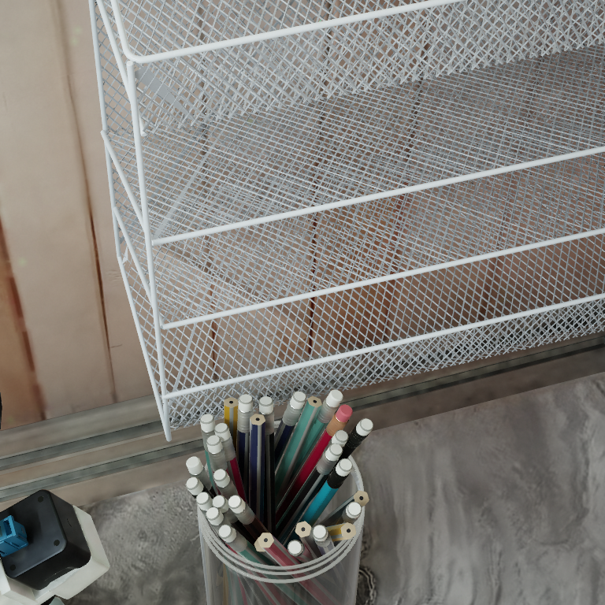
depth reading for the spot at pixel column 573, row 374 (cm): 96.7
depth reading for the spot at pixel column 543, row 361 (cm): 98.4
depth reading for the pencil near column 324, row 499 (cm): 73.0
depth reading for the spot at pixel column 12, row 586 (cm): 61.7
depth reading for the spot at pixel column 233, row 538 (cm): 68.6
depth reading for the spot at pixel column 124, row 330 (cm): 93.2
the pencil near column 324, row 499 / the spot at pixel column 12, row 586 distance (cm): 17.7
